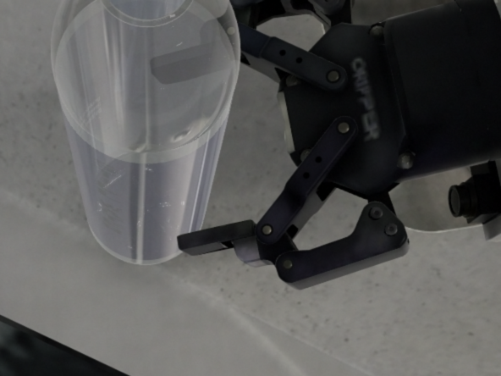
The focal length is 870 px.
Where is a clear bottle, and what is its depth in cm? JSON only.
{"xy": [149, 145], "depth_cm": 32.6}
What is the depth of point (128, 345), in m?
0.518
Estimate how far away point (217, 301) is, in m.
0.528
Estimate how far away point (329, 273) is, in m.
0.390
